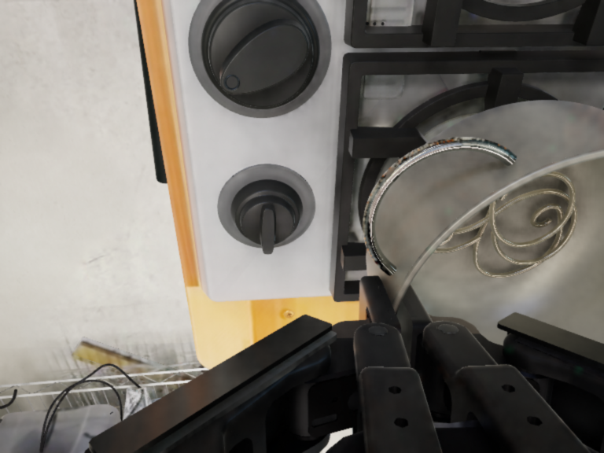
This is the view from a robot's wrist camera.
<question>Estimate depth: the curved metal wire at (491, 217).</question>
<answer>The camera is 191 mm from the curved metal wire at (491, 217).</answer>
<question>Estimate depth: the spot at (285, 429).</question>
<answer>The camera is 118 mm from the spot at (285, 429).</answer>
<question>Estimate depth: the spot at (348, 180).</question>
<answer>The camera is 233 mm from the spot at (348, 180).</answer>
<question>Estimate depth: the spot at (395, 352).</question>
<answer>The camera is 110 mm from the spot at (395, 352).</answer>
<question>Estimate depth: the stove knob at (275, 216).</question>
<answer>The camera is 233 mm from the stove knob at (275, 216).</answer>
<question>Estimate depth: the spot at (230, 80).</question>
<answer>The camera is 189 mm from the spot at (230, 80).</answer>
